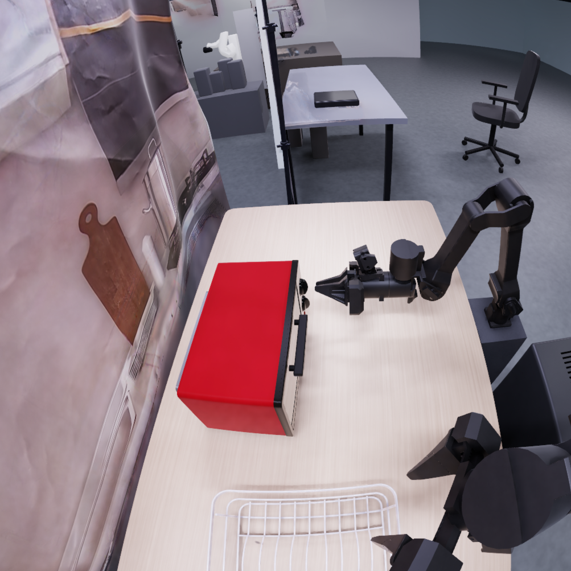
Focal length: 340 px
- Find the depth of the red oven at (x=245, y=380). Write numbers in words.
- Twenty-one inches
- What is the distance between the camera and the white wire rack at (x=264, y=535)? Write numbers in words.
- Nineteen inches
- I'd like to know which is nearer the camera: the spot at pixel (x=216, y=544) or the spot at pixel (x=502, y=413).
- The spot at pixel (x=216, y=544)
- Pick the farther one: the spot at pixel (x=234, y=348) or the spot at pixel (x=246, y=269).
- The spot at pixel (x=246, y=269)
